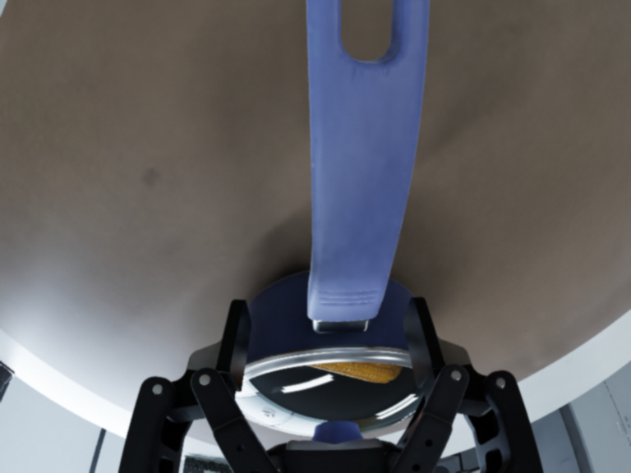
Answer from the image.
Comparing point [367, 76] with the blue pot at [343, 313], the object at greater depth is the blue pot at [343, 313].
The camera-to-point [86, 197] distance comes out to 18.4 cm.
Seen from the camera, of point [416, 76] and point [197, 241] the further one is point [197, 241].
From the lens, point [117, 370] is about 36.4 cm away.
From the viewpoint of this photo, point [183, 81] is 14.2 cm away.
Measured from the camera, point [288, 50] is 13.5 cm away.
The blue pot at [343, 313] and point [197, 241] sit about 12.7 cm from each other.
